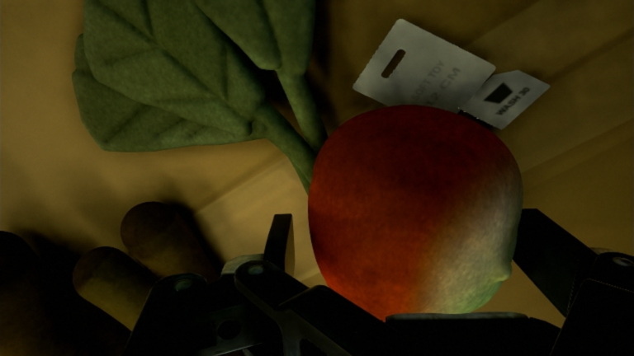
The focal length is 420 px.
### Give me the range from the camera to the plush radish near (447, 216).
13 centimetres.

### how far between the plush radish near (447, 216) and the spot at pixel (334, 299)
6 centimetres.

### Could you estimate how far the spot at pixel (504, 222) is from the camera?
14 centimetres.

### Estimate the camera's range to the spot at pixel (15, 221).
21 centimetres.

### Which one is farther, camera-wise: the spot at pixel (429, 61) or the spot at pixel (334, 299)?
The spot at pixel (429, 61).

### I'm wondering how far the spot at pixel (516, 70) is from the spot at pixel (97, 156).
19 centimetres.

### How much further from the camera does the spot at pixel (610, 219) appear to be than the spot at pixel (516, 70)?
4 centimetres.

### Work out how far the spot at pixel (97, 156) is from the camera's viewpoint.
19 centimetres.

